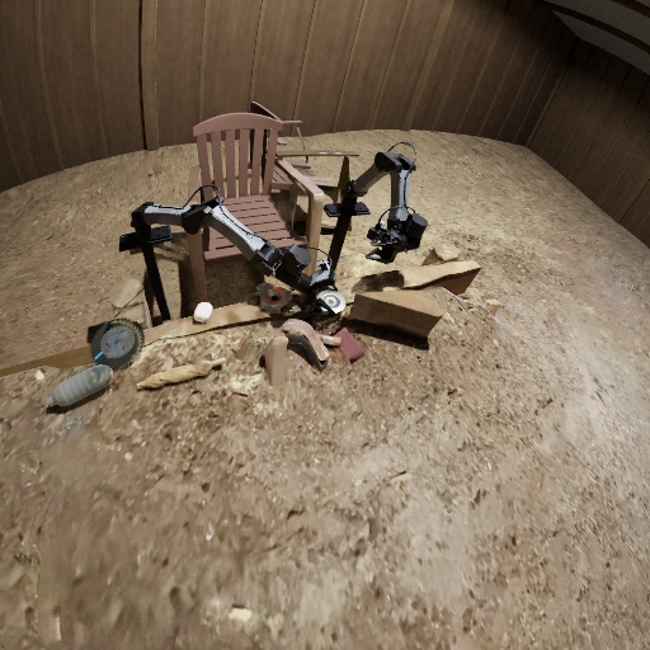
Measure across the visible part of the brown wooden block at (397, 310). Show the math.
Physical span: about 13.3 cm
Endpoints: (392, 329), (403, 290)
Span in the image = sqrt((403 - 392)^2 + (329 - 290)^2) = 41 px
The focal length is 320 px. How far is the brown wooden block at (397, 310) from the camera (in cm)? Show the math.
Distance = focal length * physical span / span in the image = 320 * 13.3 / 41 = 103.8 cm
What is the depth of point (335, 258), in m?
1.588
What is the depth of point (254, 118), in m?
1.209
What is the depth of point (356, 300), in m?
0.965
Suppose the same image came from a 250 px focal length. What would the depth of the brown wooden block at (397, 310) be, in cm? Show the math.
Distance = focal length * physical span / span in the image = 250 * 13.3 / 41 = 81.1 cm
